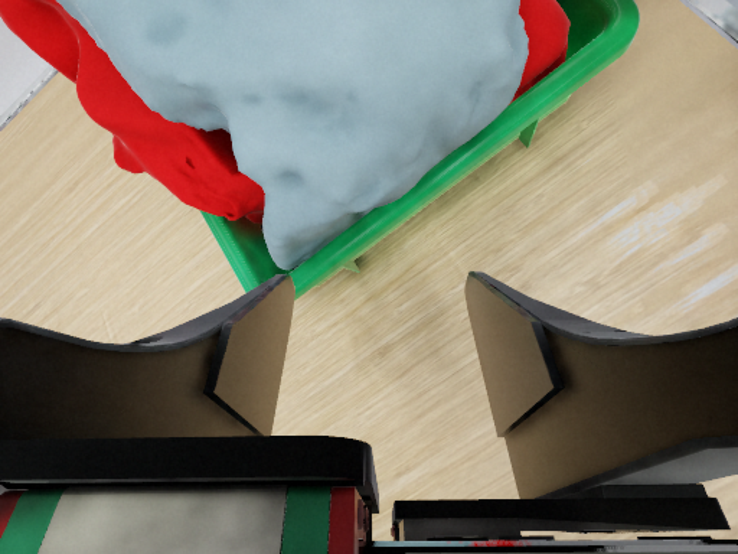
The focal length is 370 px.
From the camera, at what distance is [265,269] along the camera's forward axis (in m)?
0.229

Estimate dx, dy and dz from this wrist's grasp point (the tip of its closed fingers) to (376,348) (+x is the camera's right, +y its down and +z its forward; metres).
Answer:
(0.002, 0.051, 0.108)

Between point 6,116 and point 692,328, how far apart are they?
0.638m

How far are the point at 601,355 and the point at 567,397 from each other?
0.018 m

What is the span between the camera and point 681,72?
0.724 feet

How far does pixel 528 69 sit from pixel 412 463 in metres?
0.229

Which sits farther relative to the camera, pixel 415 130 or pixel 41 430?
pixel 415 130

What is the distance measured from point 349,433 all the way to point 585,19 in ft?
0.900

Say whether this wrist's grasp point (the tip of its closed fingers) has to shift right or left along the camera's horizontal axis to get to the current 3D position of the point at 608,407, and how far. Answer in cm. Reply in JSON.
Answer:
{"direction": "right", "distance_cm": 3.8}

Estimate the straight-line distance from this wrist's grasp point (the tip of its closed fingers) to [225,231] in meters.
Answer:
0.119

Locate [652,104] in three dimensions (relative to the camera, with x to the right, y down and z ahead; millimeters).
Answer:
(169, -103, 223)

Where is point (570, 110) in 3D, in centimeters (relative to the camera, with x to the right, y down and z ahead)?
(12.7, -10.5, 23.5)

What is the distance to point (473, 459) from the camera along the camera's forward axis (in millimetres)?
230

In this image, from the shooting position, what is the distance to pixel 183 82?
14.5cm

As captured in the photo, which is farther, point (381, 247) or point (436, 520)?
point (381, 247)

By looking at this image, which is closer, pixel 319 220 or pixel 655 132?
pixel 319 220

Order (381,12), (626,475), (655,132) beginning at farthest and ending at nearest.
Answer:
(655,132) → (381,12) → (626,475)

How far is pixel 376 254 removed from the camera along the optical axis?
261mm

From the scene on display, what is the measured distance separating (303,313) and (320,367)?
0.040 m

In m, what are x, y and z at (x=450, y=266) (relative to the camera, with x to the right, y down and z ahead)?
(0.054, -0.007, 0.246)

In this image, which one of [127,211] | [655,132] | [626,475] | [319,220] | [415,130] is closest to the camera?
[626,475]

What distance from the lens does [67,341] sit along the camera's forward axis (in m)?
0.047

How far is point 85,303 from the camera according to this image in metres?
0.330

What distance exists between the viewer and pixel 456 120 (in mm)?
155

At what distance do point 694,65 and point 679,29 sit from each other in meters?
0.025

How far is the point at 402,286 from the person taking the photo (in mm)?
253

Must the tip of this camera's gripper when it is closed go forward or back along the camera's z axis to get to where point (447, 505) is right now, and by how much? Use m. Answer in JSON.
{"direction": "back", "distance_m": 0.076}
